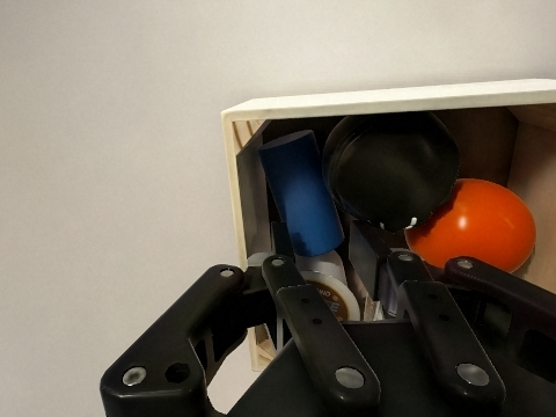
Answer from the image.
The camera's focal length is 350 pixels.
[request] Tell me the distance from the viewpoint to the black ball near (402, 175). No need to be exact.
[reply] 0.14 metres
[request] From this vantage point, how far off is pixel (547, 15)? No need to be exact.
[reply] 0.16 metres
[request] If I'm looking through this camera, how far away is pixel (81, 51)? No need to be exact.
[reply] 0.19 metres
[request] In this picture, how far from the camera is pixel (419, 372)? No need to be exact.
[reply] 0.08 metres
[request] What's the distance to pixel (342, 74) from the camera position? No need to be exact.
[reply] 0.18 metres
